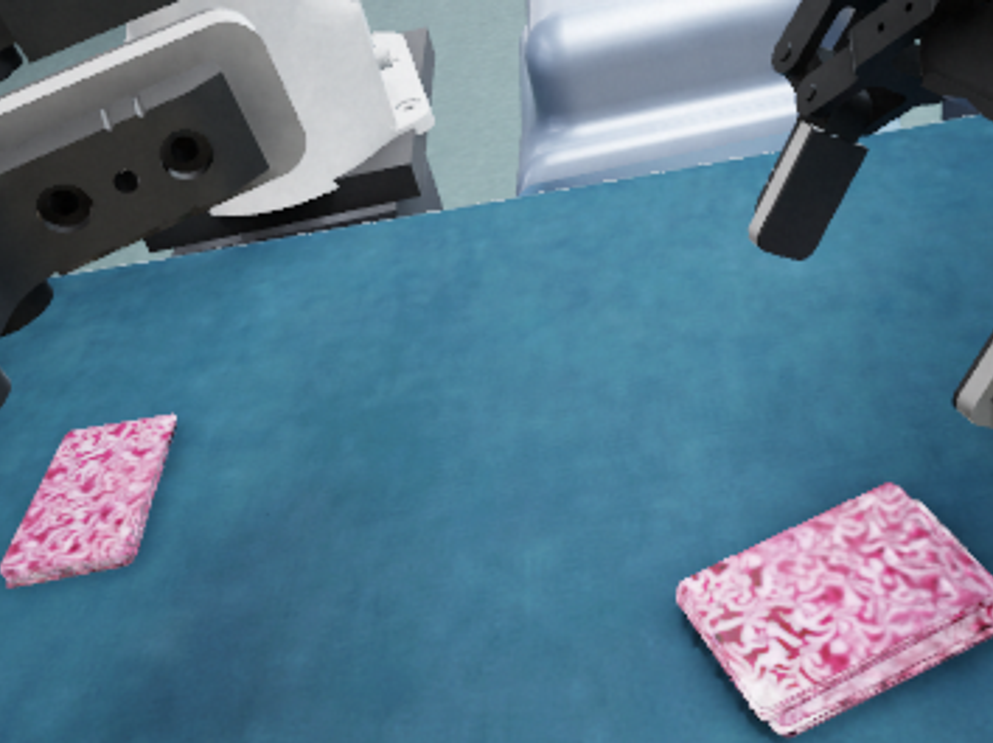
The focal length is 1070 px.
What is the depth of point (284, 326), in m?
0.555
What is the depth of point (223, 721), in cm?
37.6
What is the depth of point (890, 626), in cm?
33.6
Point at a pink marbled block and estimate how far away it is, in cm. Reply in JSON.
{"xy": [840, 564], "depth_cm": 35.8}
